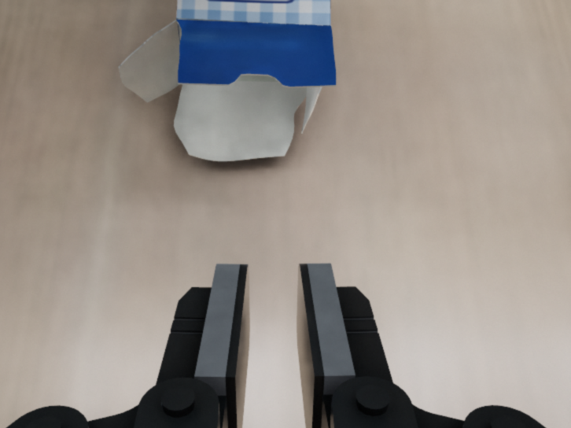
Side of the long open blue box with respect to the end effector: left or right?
Left
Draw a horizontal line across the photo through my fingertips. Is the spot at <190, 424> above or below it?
Below
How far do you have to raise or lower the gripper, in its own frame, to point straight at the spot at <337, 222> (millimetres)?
Down by 36 mm
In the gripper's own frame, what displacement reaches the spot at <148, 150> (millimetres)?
Left by 52 mm, down by 16 mm, forward by 137 mm
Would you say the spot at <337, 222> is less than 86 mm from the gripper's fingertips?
No
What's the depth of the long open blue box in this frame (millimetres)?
190 mm
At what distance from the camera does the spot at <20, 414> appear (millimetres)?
209 mm
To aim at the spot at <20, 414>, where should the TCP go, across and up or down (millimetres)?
Left by 87 mm, down by 78 mm
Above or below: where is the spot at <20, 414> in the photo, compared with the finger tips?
Below
